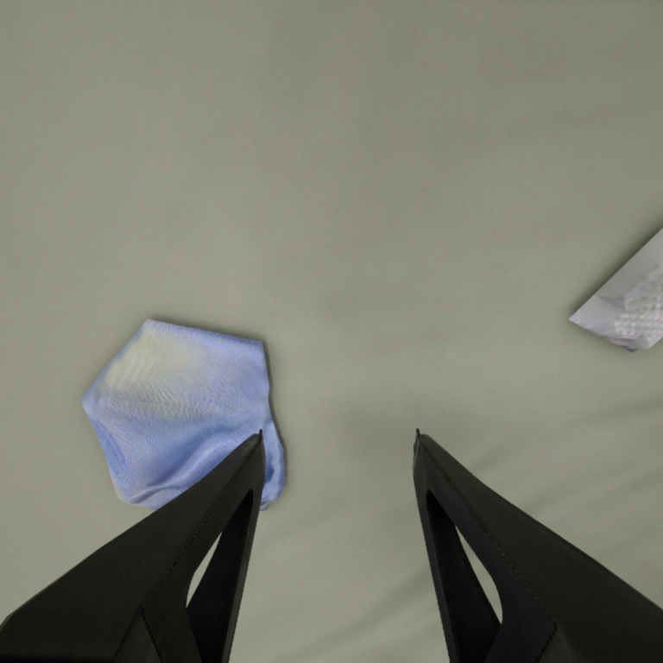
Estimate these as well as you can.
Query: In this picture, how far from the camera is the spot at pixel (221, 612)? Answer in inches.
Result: It's roughly 3.4 inches from the lens.
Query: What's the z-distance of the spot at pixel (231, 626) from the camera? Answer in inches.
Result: The camera is 3.4 inches from the spot at pixel (231, 626).
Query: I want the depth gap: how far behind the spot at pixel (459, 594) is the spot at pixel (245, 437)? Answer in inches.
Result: Around 4.2 inches, I think.
